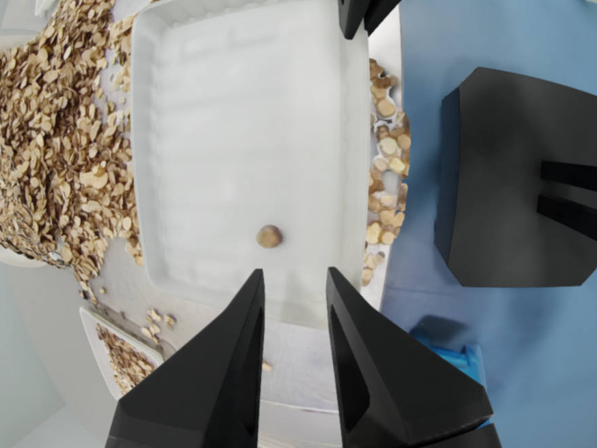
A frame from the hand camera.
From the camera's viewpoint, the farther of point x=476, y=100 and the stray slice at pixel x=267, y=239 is point x=476, y=100.
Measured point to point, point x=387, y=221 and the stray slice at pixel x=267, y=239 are 10.8 cm apart.
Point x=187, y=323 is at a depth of 30.5 cm.
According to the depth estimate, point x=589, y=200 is 49.7 cm from the camera.
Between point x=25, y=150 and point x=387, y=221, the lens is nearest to point x=387, y=221.
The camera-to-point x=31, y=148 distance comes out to 25.6 cm.
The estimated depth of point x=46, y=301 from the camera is 47.2 cm.
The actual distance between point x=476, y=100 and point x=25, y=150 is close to 93.2 cm.
